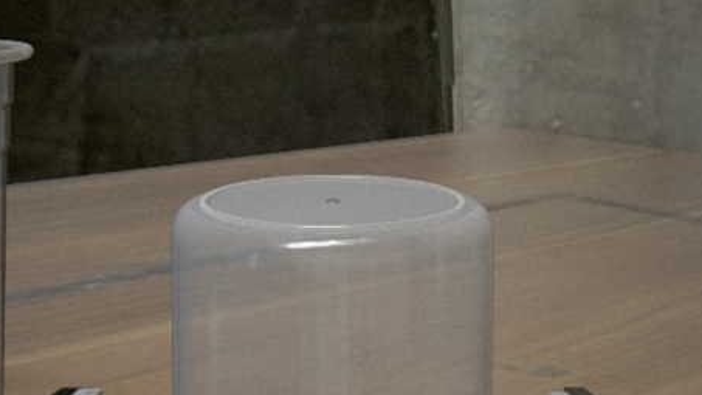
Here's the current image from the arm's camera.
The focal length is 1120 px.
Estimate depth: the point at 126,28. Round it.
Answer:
0.85 meters
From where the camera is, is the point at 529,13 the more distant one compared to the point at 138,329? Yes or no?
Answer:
Yes
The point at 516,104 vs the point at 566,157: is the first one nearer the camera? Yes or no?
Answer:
No
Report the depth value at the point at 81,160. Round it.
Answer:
0.83 meters
